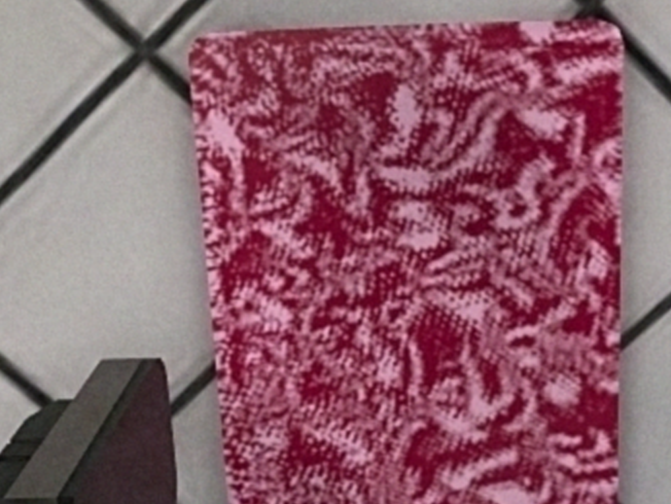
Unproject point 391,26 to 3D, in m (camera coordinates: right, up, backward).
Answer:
(0.008, 0.030, -0.164)

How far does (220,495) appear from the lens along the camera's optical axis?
0.189m

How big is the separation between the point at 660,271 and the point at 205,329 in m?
0.066

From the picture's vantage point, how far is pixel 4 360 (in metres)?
0.183

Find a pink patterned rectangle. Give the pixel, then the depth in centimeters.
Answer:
(469, 368), 17.9 centimeters

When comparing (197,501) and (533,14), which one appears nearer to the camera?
(533,14)

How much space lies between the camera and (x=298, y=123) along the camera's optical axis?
0.168 metres

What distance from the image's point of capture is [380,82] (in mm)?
166

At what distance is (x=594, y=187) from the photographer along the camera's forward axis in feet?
0.550

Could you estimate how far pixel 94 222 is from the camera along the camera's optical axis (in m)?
0.176

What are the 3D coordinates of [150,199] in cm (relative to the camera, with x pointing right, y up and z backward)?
(-2.5, 0.7, -17.4)

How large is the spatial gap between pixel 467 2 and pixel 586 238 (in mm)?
37

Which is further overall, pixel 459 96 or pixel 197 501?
pixel 197 501

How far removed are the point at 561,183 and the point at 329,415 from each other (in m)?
0.048

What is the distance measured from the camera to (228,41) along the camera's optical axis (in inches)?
6.46

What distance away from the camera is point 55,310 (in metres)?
0.180

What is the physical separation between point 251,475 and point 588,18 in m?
0.082
